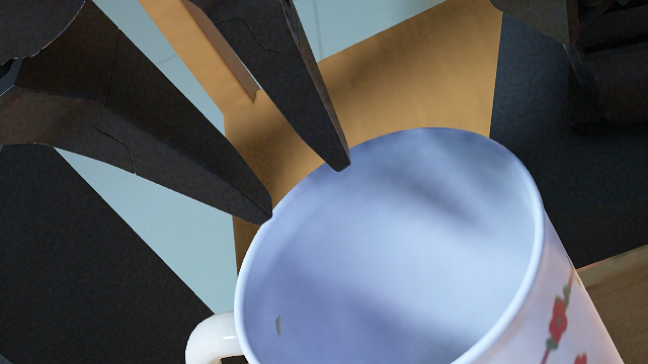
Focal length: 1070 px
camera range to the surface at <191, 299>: 80.6 centimeters
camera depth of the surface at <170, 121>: 23.7 centimeters
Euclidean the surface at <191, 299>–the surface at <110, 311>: 9.6 centimeters
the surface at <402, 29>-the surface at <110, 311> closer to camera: the surface at <110, 311>
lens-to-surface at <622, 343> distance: 37.5 centimeters
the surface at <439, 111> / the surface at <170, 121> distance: 72.0 centimeters
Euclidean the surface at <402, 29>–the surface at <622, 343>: 69.6 centimeters
